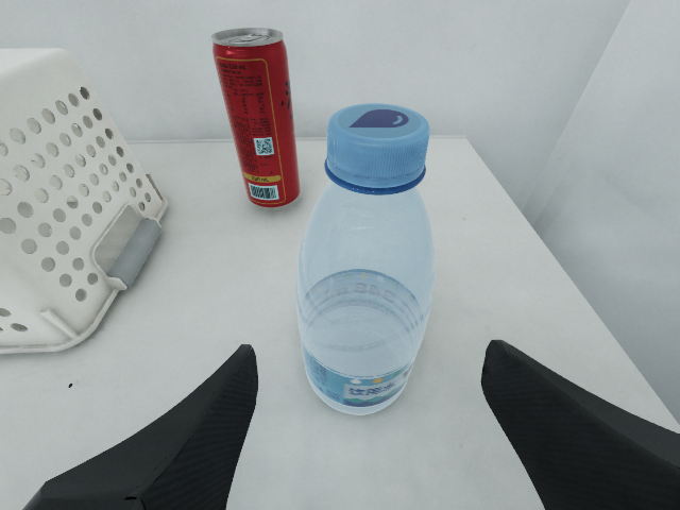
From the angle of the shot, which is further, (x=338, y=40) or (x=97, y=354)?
(x=338, y=40)

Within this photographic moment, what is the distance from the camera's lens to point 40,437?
0.177 m

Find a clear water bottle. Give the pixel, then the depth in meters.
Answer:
(361, 370), 0.136 meters

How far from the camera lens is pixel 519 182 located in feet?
1.683

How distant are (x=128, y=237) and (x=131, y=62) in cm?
22.5

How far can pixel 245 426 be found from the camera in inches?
4.25

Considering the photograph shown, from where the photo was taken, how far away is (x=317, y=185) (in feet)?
1.188

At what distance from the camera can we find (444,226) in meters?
0.310

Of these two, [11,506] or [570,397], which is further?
[11,506]

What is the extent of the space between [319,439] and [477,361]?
11.4 cm

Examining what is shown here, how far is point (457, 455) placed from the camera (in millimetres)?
172

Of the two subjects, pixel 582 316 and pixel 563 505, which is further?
pixel 582 316

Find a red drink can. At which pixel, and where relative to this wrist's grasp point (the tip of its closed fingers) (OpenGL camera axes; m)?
(264, 137), offset (-0.076, 0.144, -0.145)

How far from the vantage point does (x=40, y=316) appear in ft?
0.647

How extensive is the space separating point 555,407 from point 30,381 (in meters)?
0.283

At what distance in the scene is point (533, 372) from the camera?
95 millimetres

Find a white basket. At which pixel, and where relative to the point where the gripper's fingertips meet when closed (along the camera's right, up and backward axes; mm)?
(28, 302), offset (-199, 16, -68)

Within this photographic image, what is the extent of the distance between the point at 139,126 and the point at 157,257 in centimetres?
24.9

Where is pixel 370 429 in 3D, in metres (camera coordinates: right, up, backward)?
(0.017, -0.101, -0.181)

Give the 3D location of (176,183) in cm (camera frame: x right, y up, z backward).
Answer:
(-18.9, 8.3, -36.4)
